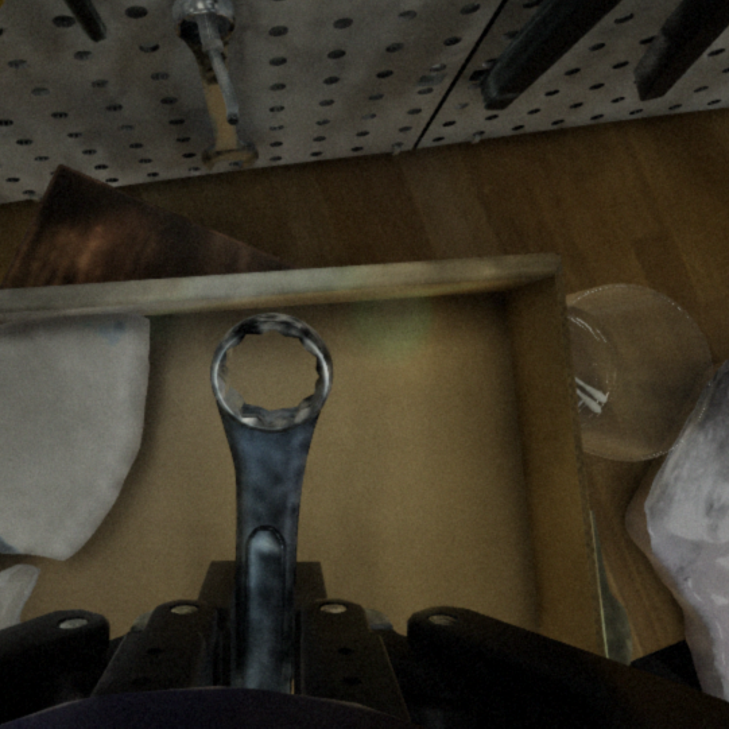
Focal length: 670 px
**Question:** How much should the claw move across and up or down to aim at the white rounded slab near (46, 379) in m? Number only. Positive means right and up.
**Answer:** -0.079, 0.054

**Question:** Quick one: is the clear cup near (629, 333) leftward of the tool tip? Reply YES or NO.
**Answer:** NO

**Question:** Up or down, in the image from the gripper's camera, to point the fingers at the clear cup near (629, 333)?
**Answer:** up

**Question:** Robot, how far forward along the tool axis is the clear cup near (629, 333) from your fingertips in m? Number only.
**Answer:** 0.212

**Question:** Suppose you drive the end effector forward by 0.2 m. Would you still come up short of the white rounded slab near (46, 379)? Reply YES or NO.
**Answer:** NO

